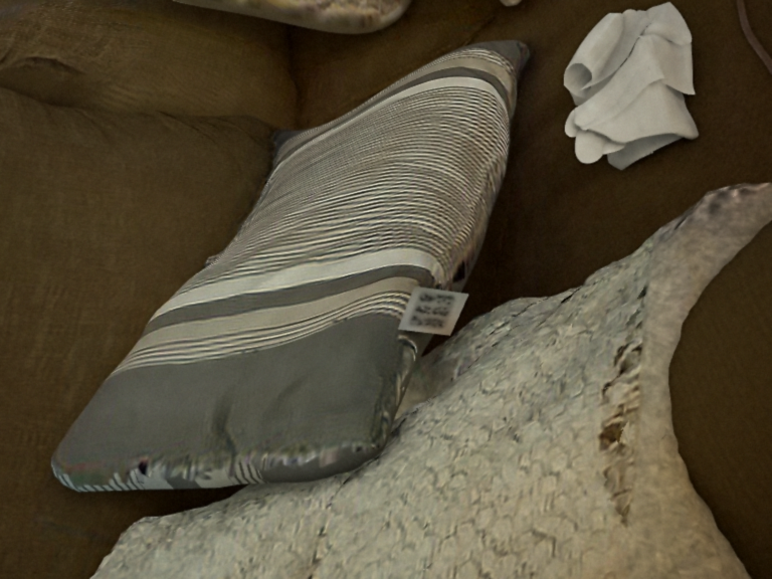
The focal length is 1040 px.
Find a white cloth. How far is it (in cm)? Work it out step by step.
Position in the image: (624, 101)
Endpoints: (569, 91), (692, 82)
Size in pixels = sqrt((692 - 569)^2 + (91 - 82)^2) = 123 px
Real size: about 11.8 cm
Distance from the camera = focal length * real size / size in pixels = 1040 * 11.8 / 123 = 99.8 cm
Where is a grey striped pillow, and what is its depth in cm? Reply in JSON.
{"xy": [307, 400], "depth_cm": 74.5}
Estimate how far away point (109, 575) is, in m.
0.783
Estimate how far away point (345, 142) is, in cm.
107.9
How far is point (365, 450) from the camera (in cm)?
72.9
